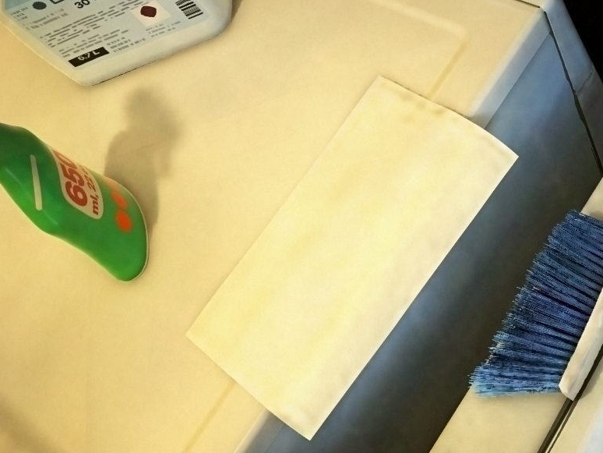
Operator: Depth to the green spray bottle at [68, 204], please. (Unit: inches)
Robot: 29.4 in.
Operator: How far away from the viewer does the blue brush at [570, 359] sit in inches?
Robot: 26.0 in.
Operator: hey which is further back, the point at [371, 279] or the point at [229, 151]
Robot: The point at [229, 151].
